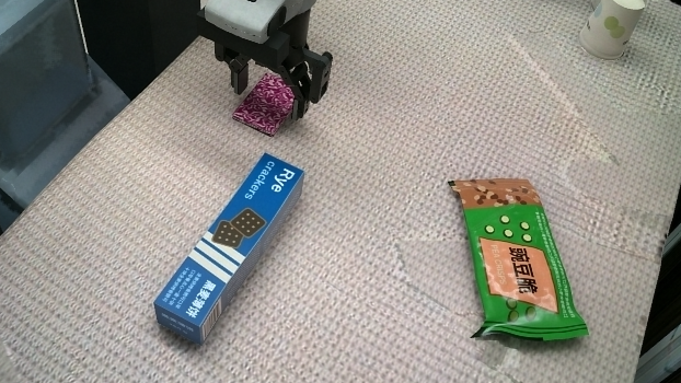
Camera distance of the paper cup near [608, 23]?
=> 94.8 centimetres
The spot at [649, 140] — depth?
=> 90.2 centimetres
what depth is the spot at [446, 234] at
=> 77.0 centimetres
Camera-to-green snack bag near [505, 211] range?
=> 76.8 centimetres
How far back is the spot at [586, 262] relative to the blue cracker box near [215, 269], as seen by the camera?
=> 11.8 centimetres
